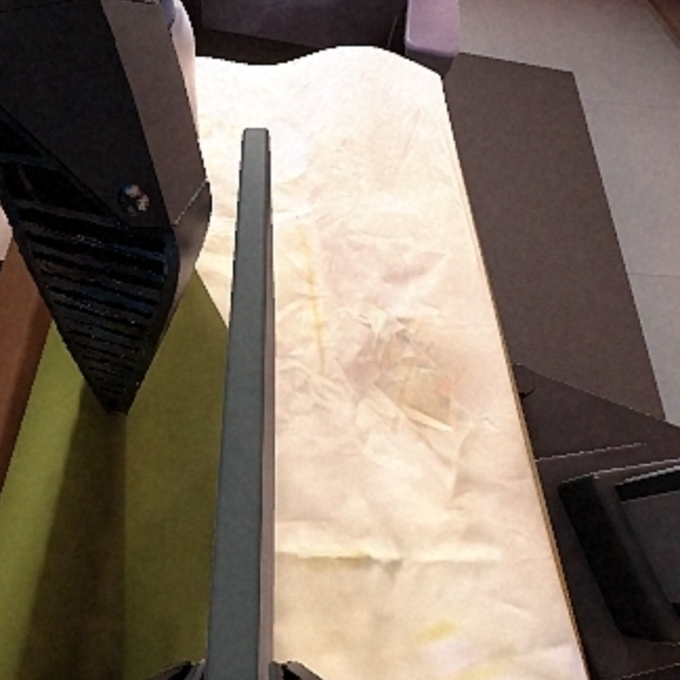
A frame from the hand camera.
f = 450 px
3D dist the surface at 676,317 to the surface at 563,290: 30.0 cm
3D dist the surface at 576,238 to the surface at 364,49: 122.9 cm
3D dist the surface at 288,74 to the surface at 219,97: 6.3 cm
